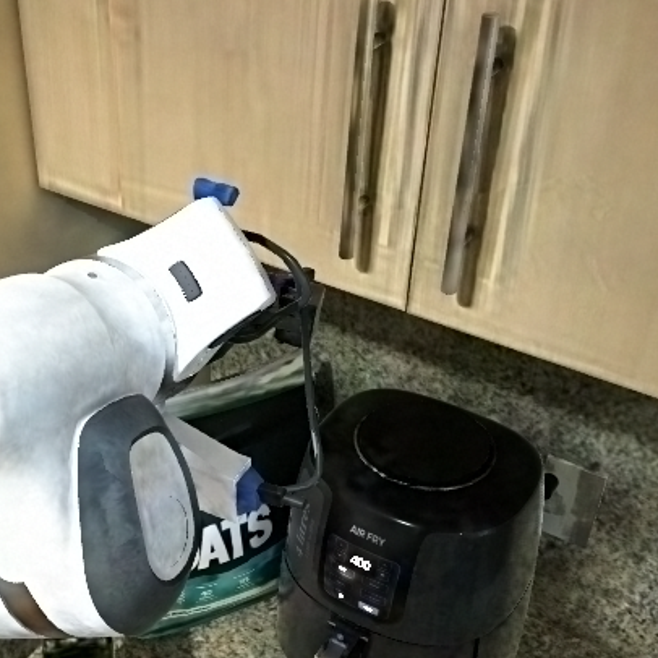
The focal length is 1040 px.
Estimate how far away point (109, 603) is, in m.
0.466
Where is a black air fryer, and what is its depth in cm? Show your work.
Position in the image: (443, 550)
Edges: (287, 536), (531, 585)
Span in pixels = sqrt((531 - 287)^2 + (585 - 536)^2) = 249 px
Physical span: about 27.4 cm
Depth = focal length * physical span / span in pixels = 1040 * 27.4 / 249 = 114.4 cm
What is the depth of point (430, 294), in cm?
83.5
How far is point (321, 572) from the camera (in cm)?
113.1
